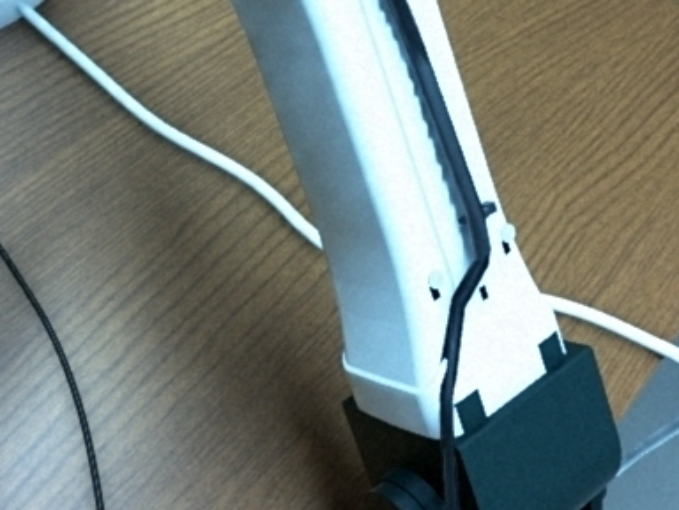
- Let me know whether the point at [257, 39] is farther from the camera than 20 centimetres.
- Yes.
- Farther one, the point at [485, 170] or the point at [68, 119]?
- The point at [68, 119].
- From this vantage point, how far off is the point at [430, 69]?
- 27.0 centimetres.
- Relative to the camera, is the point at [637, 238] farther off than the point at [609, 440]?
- Yes.
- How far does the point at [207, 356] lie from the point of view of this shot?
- 50.6 centimetres.
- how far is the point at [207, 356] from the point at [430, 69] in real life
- 27.9 centimetres.
